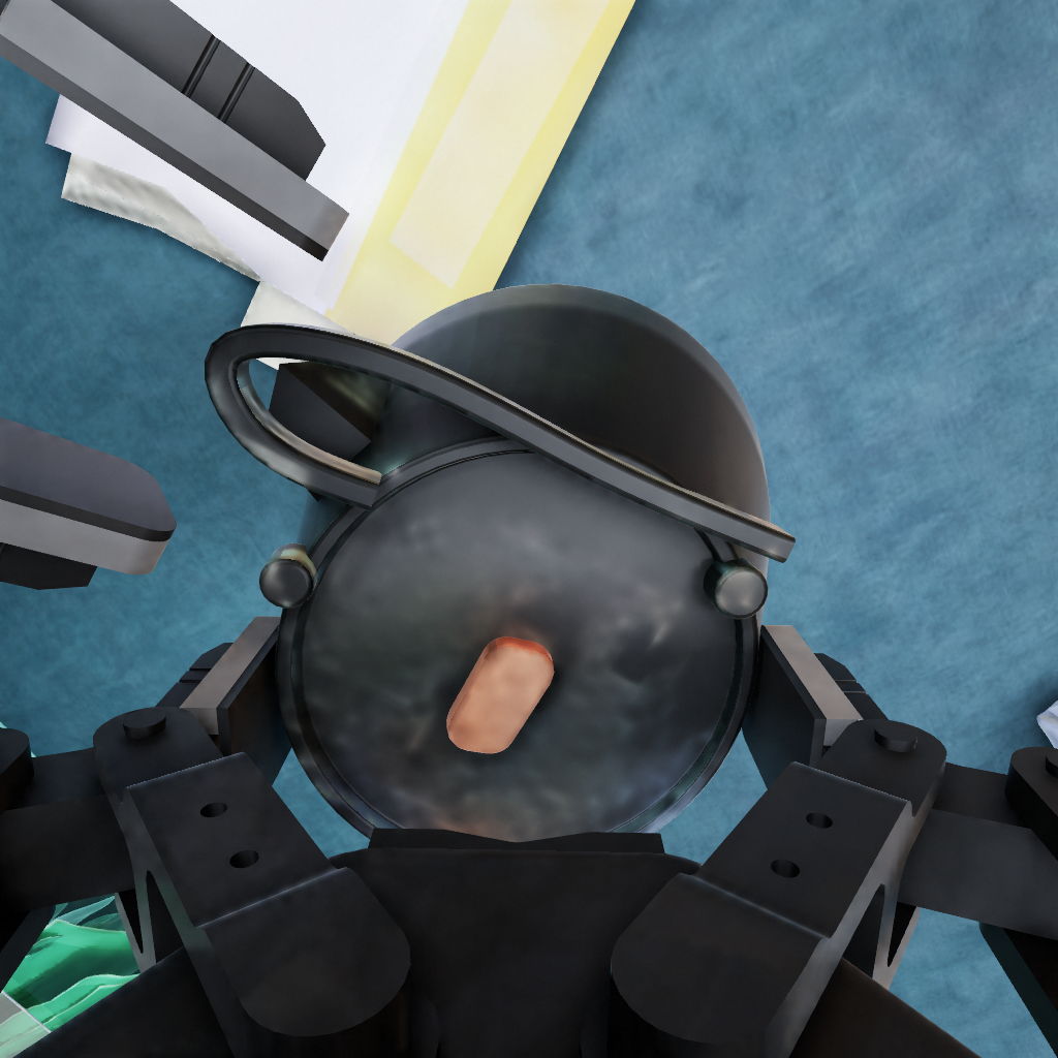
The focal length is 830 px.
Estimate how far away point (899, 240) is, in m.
0.322
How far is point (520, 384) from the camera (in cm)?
13.4
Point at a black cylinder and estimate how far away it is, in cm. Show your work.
Location: (499, 631)
Endpoints: (273, 604), (784, 530)
Apparent span = sqrt((784 - 273)**2 + (604 - 530)**2) = 516 px
Real span ~ 7.7 cm
Depth = focal length * real span / apparent span = 830 * 7.7 / 516 = 12.4 cm
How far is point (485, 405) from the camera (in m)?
0.116
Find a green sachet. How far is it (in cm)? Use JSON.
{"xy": [88, 941], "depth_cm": 30.1}
